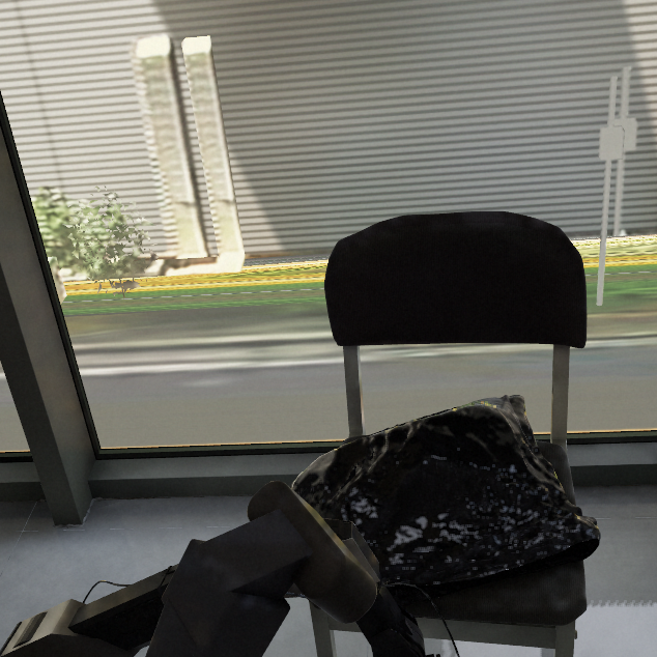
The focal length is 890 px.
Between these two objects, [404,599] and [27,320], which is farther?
[27,320]

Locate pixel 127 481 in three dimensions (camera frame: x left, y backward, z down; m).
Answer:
(0.467, -2.077, 0.356)

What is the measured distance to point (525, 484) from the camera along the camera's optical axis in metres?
1.316

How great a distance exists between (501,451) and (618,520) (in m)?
0.685

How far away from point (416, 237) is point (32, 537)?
3.956ft

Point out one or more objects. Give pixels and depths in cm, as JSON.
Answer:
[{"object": "dark chair", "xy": [409, 255], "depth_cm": 137.7}]

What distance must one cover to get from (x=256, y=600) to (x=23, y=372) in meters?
1.284

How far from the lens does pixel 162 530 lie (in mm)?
2003

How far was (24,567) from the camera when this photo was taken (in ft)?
6.372

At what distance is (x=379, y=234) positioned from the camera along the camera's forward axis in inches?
54.02

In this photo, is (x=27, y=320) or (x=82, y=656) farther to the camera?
(x=27, y=320)

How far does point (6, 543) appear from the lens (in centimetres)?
201.1

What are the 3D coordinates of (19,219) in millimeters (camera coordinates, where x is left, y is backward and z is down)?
(624, -1778, -220)

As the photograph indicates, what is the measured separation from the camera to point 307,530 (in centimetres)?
71.3

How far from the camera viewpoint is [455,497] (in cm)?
128.8

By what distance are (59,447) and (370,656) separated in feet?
2.600

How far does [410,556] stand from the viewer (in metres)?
1.210

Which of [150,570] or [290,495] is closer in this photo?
[290,495]
